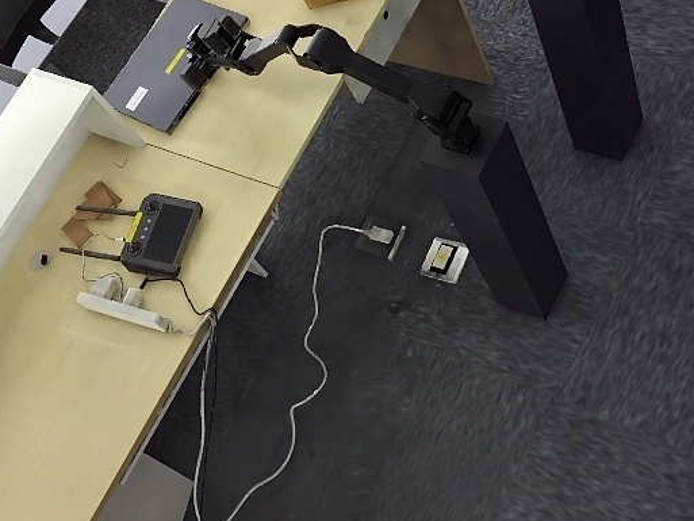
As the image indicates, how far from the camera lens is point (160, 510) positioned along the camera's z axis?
2.739 meters

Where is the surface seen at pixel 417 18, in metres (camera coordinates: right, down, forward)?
(0.200, -0.691, 3.022)

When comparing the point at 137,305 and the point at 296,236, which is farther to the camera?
the point at 296,236

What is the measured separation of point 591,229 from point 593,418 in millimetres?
524

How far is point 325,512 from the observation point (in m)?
2.756

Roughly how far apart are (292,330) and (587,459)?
900 mm

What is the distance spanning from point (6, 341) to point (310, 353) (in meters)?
0.895

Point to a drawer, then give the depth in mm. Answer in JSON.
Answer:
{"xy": [387, 29], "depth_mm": 2518}

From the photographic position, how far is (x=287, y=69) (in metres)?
2.479

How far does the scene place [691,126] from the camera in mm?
2891

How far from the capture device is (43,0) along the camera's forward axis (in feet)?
10.688

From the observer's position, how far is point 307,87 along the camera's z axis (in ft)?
7.984

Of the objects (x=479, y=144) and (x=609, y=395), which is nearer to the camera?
(x=479, y=144)

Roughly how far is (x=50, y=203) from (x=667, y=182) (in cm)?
160.0

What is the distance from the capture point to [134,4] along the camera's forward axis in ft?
10.460

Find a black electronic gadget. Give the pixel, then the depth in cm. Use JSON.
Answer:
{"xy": [161, 232], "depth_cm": 233.4}

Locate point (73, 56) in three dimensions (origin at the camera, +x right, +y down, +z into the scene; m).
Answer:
(-0.838, -0.627, 3.189)

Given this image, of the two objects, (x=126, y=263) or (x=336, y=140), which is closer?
(x=126, y=263)

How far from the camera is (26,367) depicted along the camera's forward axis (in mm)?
2356

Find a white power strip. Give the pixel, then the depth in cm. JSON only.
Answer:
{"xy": [126, 310], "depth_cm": 226.6}
